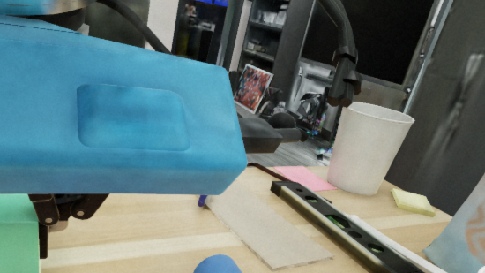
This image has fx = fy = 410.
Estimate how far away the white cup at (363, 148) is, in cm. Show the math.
Actual size ≈ 8.6 cm
Edge pixels: (334, 141), (394, 157)
Size in pixels = √((394 − 334)² + (157 − 141)²) = 62 px
Distance from the camera = focal length × actual size ÷ size in pixels = 410 × 8.6 ÷ 62 = 56.9 cm
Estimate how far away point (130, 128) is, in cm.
10.5
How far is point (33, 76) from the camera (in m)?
0.107
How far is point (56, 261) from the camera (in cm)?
35.7
